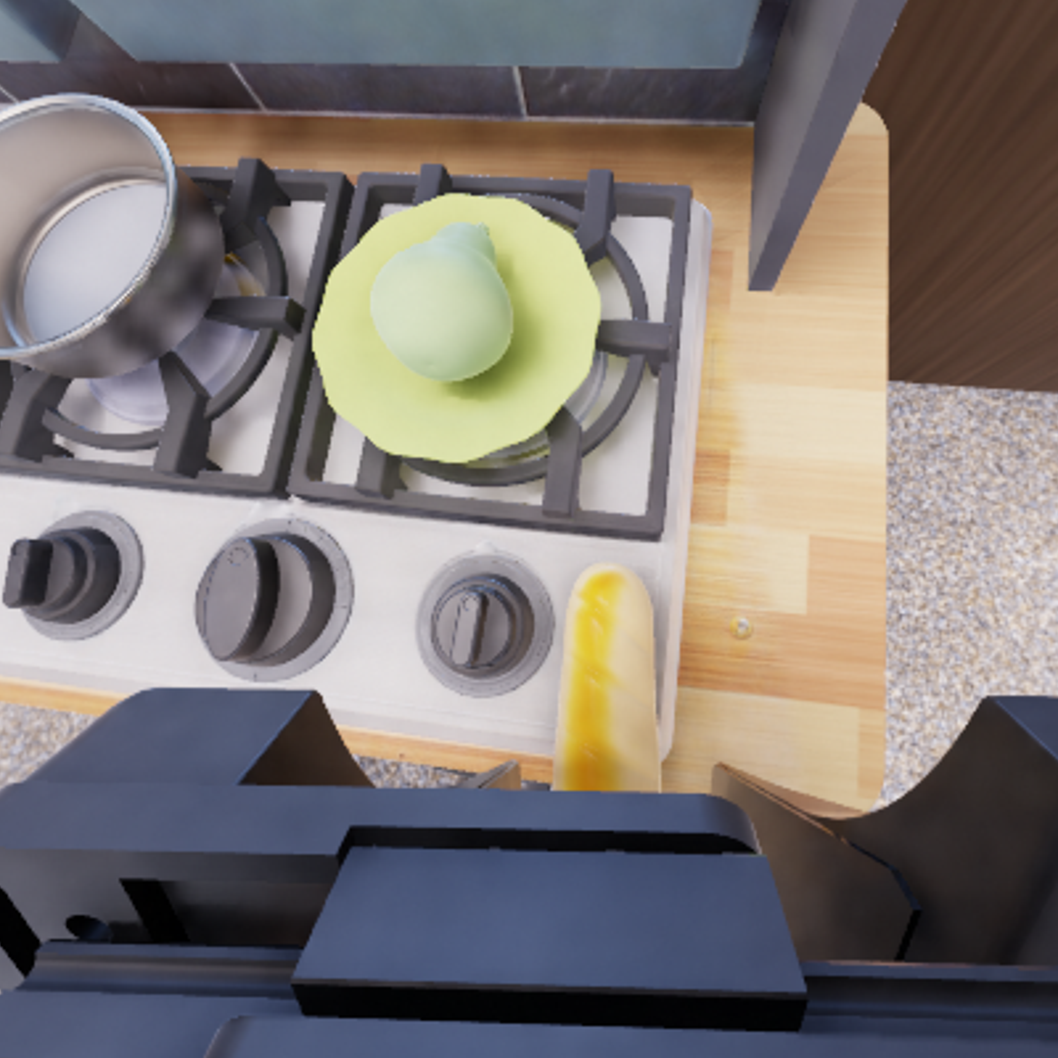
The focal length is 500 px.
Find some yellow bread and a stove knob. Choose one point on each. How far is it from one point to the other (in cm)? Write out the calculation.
Yellow bread: pixel (617, 646), depth ≈ 14.9 cm
Stove knob: pixel (260, 617), depth ≈ 16.4 cm
Gap across the image ≈ 11.6 cm
Depth gap = 16.4 - 14.9 = 1.5 cm
Distance = sqrt(gap across the image^2 + depth gap^2) = sqrt(11.6^2 + 1.5^2) = 11.7 cm
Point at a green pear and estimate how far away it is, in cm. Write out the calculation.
Pixel: (416, 316)
Opposite edges: (376, 328), (504, 285)
Apparent size = sqrt((504 - 376)^2 + (328 - 285)^2) = 135 px
Physical size ≈ 3.8 cm
Depth = focal length * physical size / apparent size = 500 * 3.8 / 135 = 14.1 cm
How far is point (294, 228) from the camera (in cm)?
21.3
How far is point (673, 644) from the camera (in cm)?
17.3
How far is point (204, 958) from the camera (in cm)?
3.4
